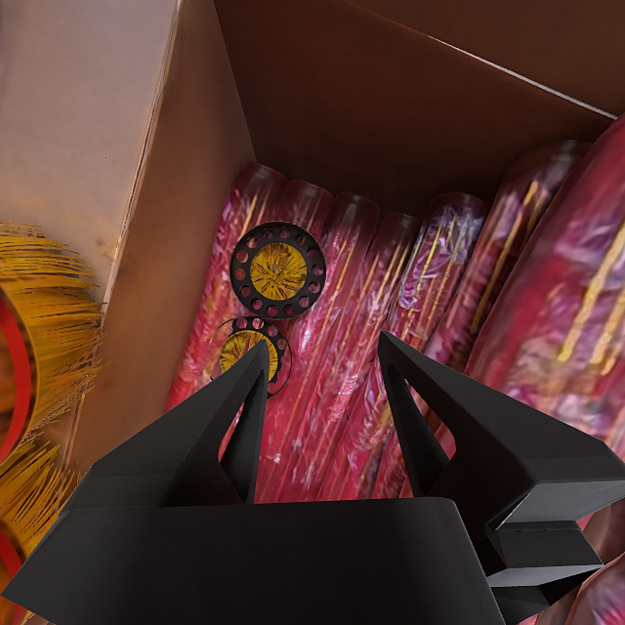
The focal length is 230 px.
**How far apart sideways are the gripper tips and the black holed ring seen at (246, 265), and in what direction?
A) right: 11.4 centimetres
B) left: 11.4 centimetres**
B

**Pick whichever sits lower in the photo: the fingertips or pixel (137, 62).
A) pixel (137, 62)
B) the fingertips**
B

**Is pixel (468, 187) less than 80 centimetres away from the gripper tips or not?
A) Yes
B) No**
A

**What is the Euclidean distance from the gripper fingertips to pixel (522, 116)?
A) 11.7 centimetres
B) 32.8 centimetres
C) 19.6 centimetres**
B

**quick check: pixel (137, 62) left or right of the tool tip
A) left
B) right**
A

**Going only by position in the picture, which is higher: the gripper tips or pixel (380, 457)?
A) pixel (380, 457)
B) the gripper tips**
B

